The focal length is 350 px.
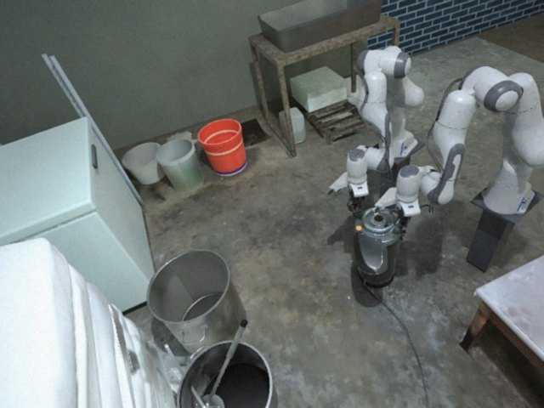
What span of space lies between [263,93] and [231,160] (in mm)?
758

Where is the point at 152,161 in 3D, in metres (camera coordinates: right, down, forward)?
(-0.968, -0.341, 2.812)

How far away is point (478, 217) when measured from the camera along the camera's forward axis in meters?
2.127

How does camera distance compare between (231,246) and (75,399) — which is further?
(231,246)

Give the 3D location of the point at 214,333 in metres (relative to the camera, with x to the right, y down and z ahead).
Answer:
(-0.274, 0.619, 1.658)

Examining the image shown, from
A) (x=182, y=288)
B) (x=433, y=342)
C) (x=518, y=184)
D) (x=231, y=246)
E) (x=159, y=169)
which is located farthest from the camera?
(x=159, y=169)

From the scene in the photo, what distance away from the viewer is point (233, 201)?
2.625 metres

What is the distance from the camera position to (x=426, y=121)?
2.899m

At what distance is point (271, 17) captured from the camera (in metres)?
2.671

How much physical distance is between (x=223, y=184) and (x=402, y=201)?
165.8cm

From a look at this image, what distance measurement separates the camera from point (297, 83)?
3275mm

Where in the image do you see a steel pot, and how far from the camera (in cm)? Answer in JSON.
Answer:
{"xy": [213, 311], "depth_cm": 156.6}

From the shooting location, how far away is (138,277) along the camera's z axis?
192.1cm

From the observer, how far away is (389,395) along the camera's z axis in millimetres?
1535

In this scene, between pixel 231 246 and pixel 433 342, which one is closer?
pixel 433 342

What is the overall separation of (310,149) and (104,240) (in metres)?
1.791

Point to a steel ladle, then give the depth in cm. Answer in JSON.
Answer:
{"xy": [218, 401], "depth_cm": 161.0}

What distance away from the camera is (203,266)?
1883 mm

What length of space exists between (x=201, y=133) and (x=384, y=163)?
5.585 ft
